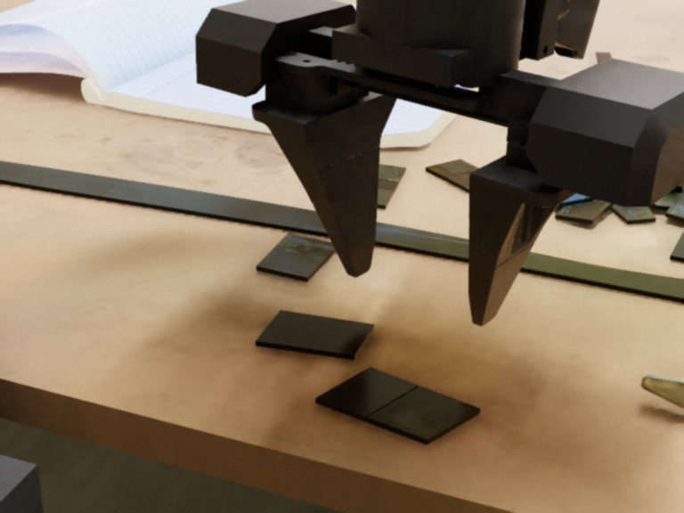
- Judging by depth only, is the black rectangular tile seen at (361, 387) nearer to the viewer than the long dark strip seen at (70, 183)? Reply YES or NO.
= YES
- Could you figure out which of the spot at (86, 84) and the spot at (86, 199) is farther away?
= spot at (86, 84)
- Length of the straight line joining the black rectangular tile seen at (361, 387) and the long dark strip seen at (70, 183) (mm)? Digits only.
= 230
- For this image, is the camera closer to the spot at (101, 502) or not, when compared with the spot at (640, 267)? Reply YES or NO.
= NO
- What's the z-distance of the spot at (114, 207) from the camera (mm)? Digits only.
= 512
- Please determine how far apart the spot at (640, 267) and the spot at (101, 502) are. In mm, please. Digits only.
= 1164
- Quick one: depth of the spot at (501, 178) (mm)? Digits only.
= 329
